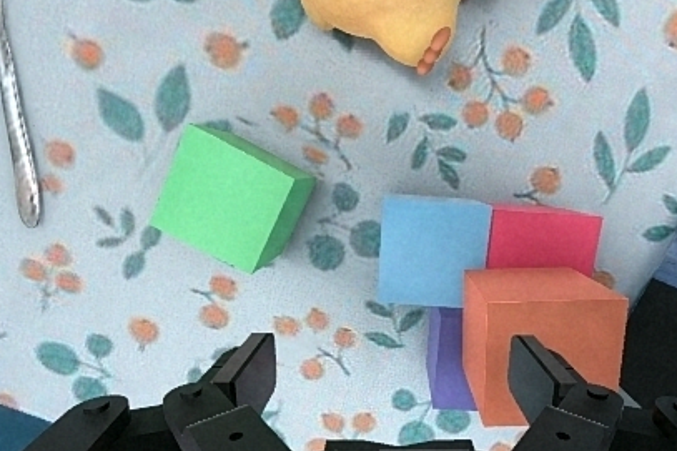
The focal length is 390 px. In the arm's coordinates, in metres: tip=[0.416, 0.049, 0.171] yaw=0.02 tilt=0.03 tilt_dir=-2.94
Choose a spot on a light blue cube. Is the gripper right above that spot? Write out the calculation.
Light blue cube: at (448, 228)
Spot straight below the gripper: (395, 275)
Error right in the image ≈ 0.034 m
Error up in the image ≈ 0.032 m
Image right, in the arm's axes = (cos(yaw), sin(yaw)) = (cos(0.02), sin(0.02)) = (1.000, 0.020)
Image up, in the arm's axes = (-sin(yaw), cos(yaw)) = (-0.020, 1.000)
Move = error right · image right + error up · image up = 0.034 · (1.000, 0.020) + 0.032 · (-0.020, 1.000) = (0.033, 0.033) m
Goal = tip + move = (0.416, 0.049) + (0.033, 0.033) = (0.449, 0.082) m
Length of the move = √(0.033² + 0.033²) = 0.047 m
Lined up (within 0.02 m)? 0.047 ≥ 0.02, so no
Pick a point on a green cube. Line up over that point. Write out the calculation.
Green cube: at (230, 177)
Spot straight below the gripper: (395, 275)
Error right in the image ≈ -0.104 m
Error up in the image ≈ 0.061 m
Image right, in the arm's axes = (cos(yaw), sin(yaw)) = (cos(0.02), sin(0.02)) = (1.000, 0.020)
Image up, in the arm's axes = (-sin(yaw), cos(yaw)) = (-0.020, 1.000)
Move = error right · image right + error up · image up = -0.104 · (1.000, 0.020) + 0.061 · (-0.020, 1.000) = (-0.105, 0.059) m
Goal = tip + move = (0.416, 0.049) + (-0.105, 0.059) = (0.311, 0.108) m
Length of the move = √((-0.105)² + 0.059²) = 0.120 m
Lined up before moving (within 0.02 m)? 0.120 ≥ 0.02, so no
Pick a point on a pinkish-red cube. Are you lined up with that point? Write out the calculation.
Pinkish-red cube: at (564, 243)
Spot straight below the gripper: (395, 275)
Error right in the image ≈ 0.111 m
Error up in the image ≈ 0.025 m
Image right, in the arm's axes = (cos(yaw), sin(yaw)) = (cos(0.02), sin(0.02)) = (1.000, 0.020)
Image up, in the arm's axes = (-sin(yaw), cos(yaw)) = (-0.020, 1.000)
Move = error right · image right + error up · image up = 0.111 · (1.000, 0.020) + 0.025 · (-0.020, 1.000) = (0.111, 0.027) m
Goal = tip + move = (0.416, 0.049) + (0.111, 0.027) = (0.527, 0.076) m
Length of the move = √(0.111² + 0.027²) = 0.114 m
Lined up (within 0.02 m)? 0.114 ≥ 0.02, so no
